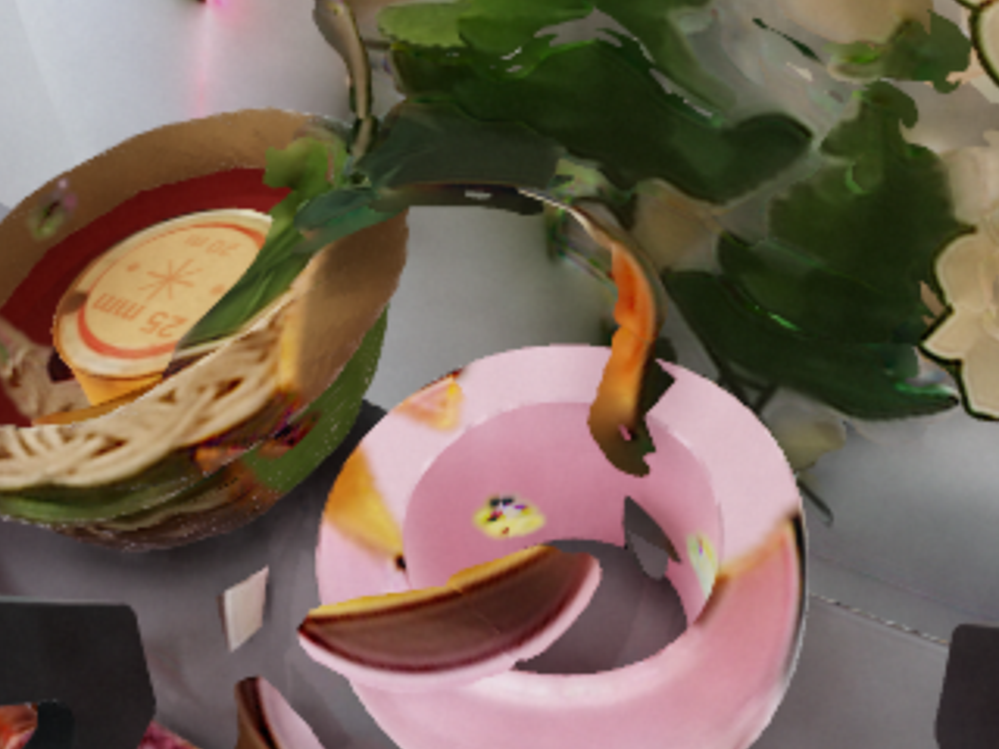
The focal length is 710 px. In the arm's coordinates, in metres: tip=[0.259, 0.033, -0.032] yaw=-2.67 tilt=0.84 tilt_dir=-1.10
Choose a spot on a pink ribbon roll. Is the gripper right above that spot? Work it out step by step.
Pink ribbon roll: at (644, 738)
Spot straight below the gripper: (537, 739)
Offset right in the image ~ 0.013 m
Offset up in the image ~ 0.000 m
Image right, in the arm's axes = (cos(yaw), sin(yaw)) = (cos(-2.67), sin(-2.67)) = (-0.891, -0.454)
Image up, in the arm's axes = (-sin(yaw), cos(yaw)) = (0.454, -0.891)
Move = offset right * image right + offset up * image up = 0.013 * (-0.891, -0.454) + 0.000 * (0.454, -0.891) = (-0.012, -0.006) m
Goal = tip + move = (0.259, 0.033) + (-0.012, -0.006) = (0.247, 0.027) m
Distance to move = sqrt((-0.012)**2 + (-0.006)**2) = 0.013 m
Lined up (within 0.02 m)? 0.013 < 0.02, so yes
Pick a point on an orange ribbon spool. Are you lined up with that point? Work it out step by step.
Orange ribbon spool: at (113, 313)
Spot straight below the gripper: (537, 739)
Offset right in the image ~ -0.101 m
Offset up in the image ~ 0.080 m
Image right, in the arm's axes = (cos(yaw), sin(yaw)) = (cos(-2.67), sin(-2.67)) = (-0.891, -0.454)
Image up, in the arm's axes = (-sin(yaw), cos(yaw)) = (0.454, -0.891)
Move = offset right * image right + offset up * image up = -0.101 * (-0.891, -0.454) + 0.080 * (0.454, -0.891) = (0.126, -0.025) m
Goal = tip + move = (0.259, 0.033) + (0.126, -0.025) = (0.385, 0.008) m
Distance to move = sqrt(0.126**2 + (-0.025)**2) = 0.128 m
Lined up (within 0.02 m)? 0.128 >= 0.02, so no
